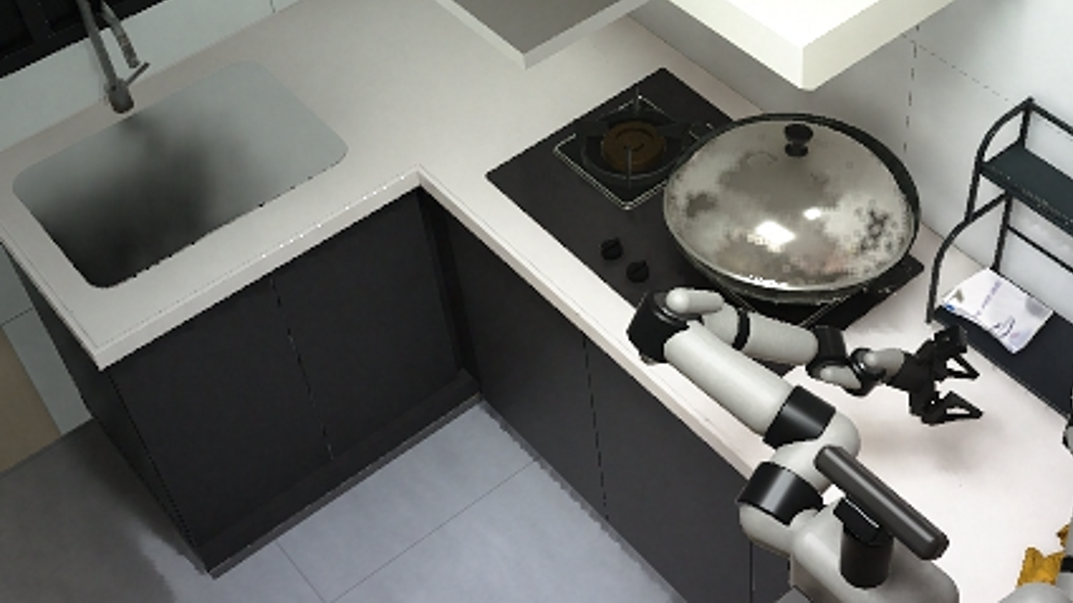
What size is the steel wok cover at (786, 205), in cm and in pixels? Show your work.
Physical span ≈ 40.1 cm
Opposite edges: (664, 205), (908, 205)
Apparent span = 908 − 664 = 244 px
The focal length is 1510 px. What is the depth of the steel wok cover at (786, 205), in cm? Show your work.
Depth = focal length × physical span ÷ apparent span = 1510 × 40.1 ÷ 244 = 248.2 cm
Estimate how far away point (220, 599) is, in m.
3.245
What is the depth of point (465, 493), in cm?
340.1
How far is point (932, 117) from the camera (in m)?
2.589
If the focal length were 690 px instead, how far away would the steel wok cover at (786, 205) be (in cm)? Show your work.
Depth = focal length × physical span ÷ apparent span = 690 × 40.1 ÷ 244 = 113.4 cm
